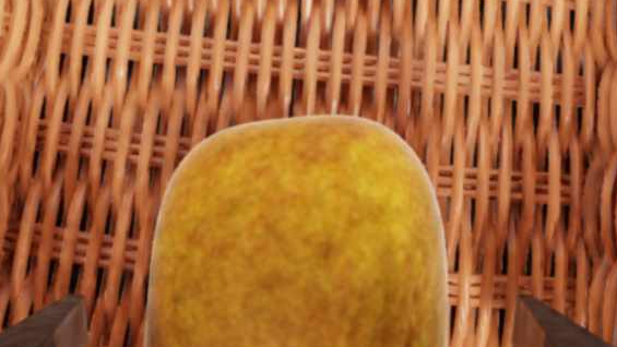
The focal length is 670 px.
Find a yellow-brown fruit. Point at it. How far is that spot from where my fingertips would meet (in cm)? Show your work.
Where the fingertips would meet: at (306, 328), depth ≈ 12.3 cm
Yellow-brown fruit: at (295, 243), depth ≈ 10.5 cm
Ahead = object depth - fingertip depth = 10.5 - 12.3 = -1.8 cm
Right of the fingertips ≈ -0.1 cm
Down from the fingertips ≈ -1.9 cm
Total distance = sqrt(ahead^2 + right^2 + down^2) = sqrt((-1.8)^2 + (-0.1)^2 + (-1.9)^2) = 2.6 cm
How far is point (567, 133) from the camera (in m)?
0.152
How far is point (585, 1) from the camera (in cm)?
15.6
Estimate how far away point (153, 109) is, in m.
0.150
